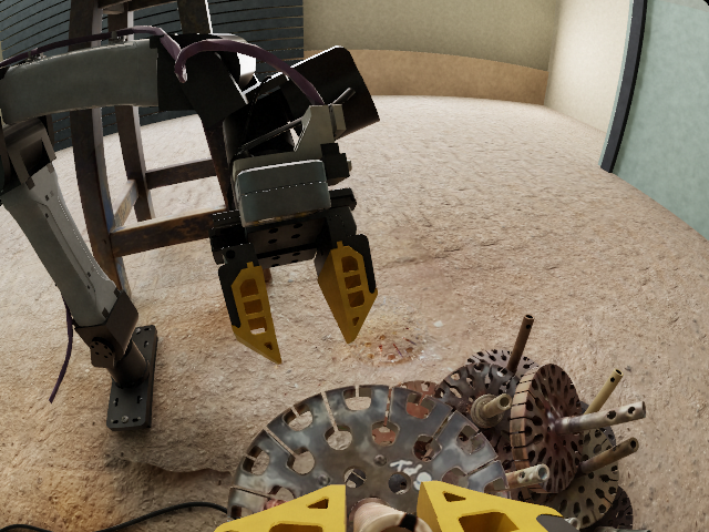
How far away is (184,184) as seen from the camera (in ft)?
3.427

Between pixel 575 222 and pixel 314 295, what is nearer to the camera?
pixel 314 295

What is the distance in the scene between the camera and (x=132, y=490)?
31.7 cm

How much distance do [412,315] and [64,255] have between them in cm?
53.1

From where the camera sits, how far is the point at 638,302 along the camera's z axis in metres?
0.606

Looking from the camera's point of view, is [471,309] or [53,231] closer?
[53,231]

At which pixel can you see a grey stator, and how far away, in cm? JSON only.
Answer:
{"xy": [279, 471], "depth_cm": 14.3}

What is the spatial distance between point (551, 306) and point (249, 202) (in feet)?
2.121

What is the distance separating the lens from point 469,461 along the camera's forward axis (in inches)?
5.65

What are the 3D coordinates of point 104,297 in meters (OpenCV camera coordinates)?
(-0.308, 0.039, 0.344)

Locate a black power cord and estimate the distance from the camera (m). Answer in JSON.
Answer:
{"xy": [168, 508], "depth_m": 0.304}

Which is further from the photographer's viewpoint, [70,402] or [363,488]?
[70,402]

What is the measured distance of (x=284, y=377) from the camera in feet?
1.597

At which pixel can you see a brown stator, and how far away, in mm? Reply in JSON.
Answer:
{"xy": [542, 422], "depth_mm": 269}

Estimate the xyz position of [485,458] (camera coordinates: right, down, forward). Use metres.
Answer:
(0.065, 0.096, 0.144)

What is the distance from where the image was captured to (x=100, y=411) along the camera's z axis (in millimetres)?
401

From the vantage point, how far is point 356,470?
1.085ft

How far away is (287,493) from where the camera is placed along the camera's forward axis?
34.6 cm

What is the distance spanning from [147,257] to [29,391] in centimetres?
42.1

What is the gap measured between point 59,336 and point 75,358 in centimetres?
9.7
